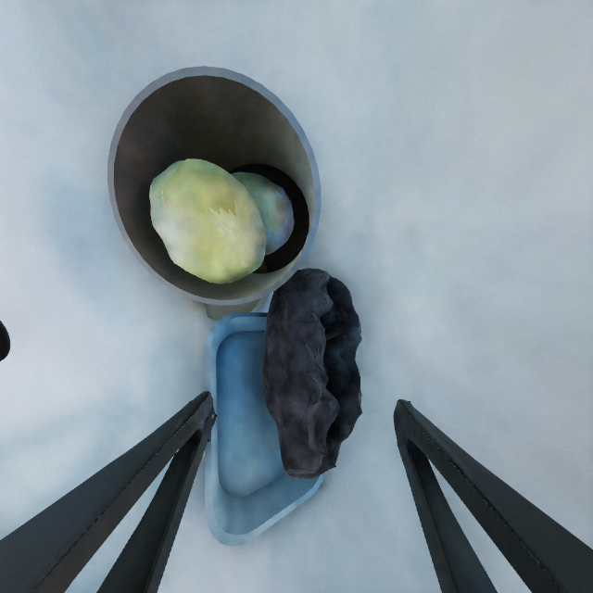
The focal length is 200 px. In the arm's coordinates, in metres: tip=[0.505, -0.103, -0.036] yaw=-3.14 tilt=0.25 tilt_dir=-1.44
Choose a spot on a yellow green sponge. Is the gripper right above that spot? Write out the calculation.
Yellow green sponge: pixel (233, 226)
Where the gripper would land: (303, 396)
Gap right in the image ≈ -0.031 m
Gap up in the image ≈ 0.080 m
Image right, in the arm's axes = (cos(yaw), sin(yaw)) = (cos(-3.14), sin(-3.14)) = (-1.000, -0.002)
Image up, in the arm's axes = (-sin(yaw), cos(yaw)) = (0.002, -1.000)
Move = gap right * image right + gap up * image up = -0.031 * (-1.000, -0.002) + 0.080 * (0.002, -1.000) = (0.031, -0.080) m
Goal = tip + move = (0.505, -0.103) + (0.031, -0.080) = (0.536, -0.183) m
Length of the move = sqrt(0.031^2 + (-0.080)^2) = 0.086 m
Lined up (within 0.02 m)? 0.086 >= 0.02, so no
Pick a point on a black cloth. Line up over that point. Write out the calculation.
Black cloth: pixel (321, 343)
Where the gripper would land: (303, 396)
Gap right in the image ≈ 0.009 m
Gap up in the image ≈ 0.026 m
Image right, in the arm's axes = (cos(yaw), sin(yaw)) = (cos(-3.14), sin(-3.14)) = (-1.000, -0.002)
Image up, in the arm's axes = (-sin(yaw), cos(yaw)) = (0.002, -1.000)
Move = gap right * image right + gap up * image up = 0.009 * (-1.000, -0.002) + 0.026 * (0.002, -1.000) = (-0.009, -0.026) m
Goal = tip + move = (0.505, -0.103) + (-0.009, -0.026) = (0.496, -0.129) m
Length of the move = sqrt((-0.009)^2 + (-0.026)^2) = 0.028 m
Lined up already (within 0.02 m)? 0.028 >= 0.02, so no
